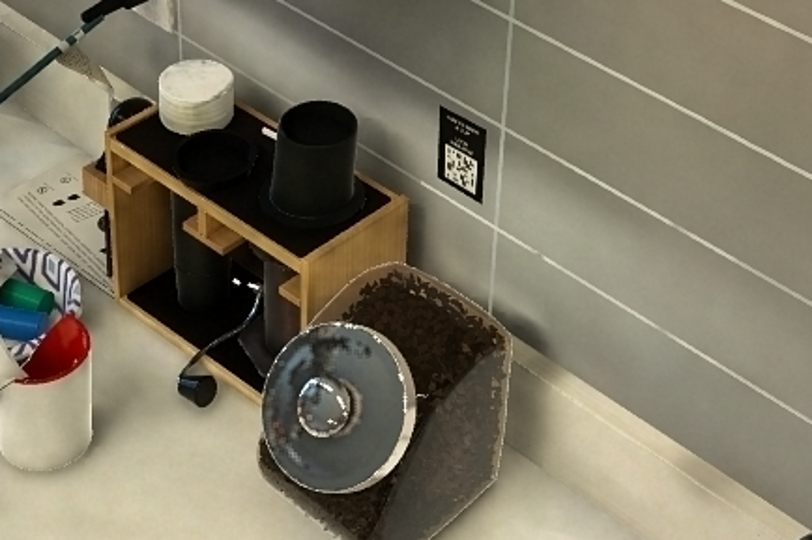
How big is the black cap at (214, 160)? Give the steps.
Physical size ~ 7.3 cm
Edges: (170, 160), (255, 160)
Size in pixels = 255 - 170 = 85 px
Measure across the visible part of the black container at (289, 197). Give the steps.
Physical size ~ 11.0 cm
Edges: (311, 101), (311, 231)
Size in pixels = 231 - 101 = 130 px
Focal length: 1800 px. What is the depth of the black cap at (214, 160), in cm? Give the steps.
Distance = focal length * physical size / size in pixels = 1800 * 7.3 / 85 = 154.6 cm
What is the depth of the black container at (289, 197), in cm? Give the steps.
Distance = focal length * physical size / size in pixels = 1800 * 11.0 / 130 = 152.3 cm
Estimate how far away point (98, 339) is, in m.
1.655
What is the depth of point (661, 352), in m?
1.411
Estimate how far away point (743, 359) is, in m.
1.349
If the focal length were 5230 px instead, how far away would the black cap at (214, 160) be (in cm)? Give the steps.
Distance = focal length * physical size / size in pixels = 5230 * 7.3 / 85 = 449.2 cm
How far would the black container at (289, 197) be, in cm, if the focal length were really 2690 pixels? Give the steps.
Distance = focal length * physical size / size in pixels = 2690 * 11.0 / 130 = 227.6 cm
